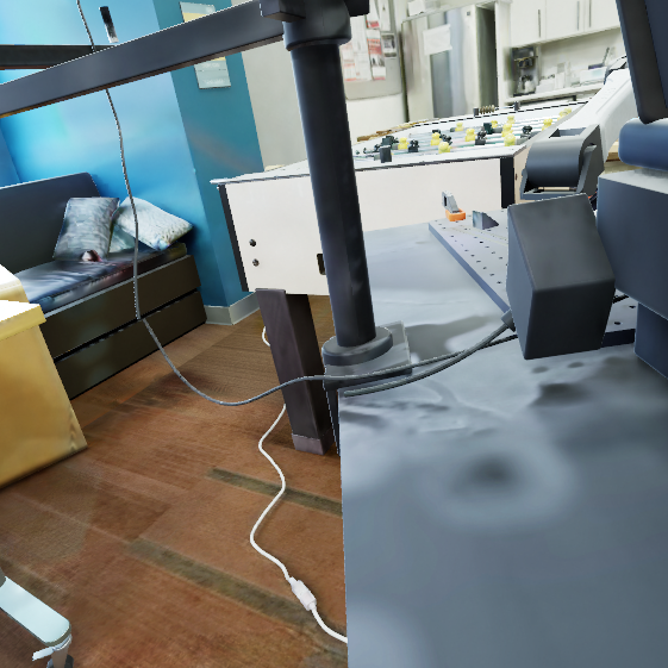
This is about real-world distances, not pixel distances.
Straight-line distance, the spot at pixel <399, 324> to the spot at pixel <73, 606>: 122 cm.
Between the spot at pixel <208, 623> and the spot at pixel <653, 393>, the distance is 111 cm.
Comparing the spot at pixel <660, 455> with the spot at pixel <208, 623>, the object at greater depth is the spot at pixel <208, 623>.
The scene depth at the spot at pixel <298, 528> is 137 cm.
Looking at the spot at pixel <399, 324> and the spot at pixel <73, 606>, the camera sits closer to the spot at pixel <399, 324>.
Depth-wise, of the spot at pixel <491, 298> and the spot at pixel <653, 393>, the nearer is the spot at pixel <653, 393>.
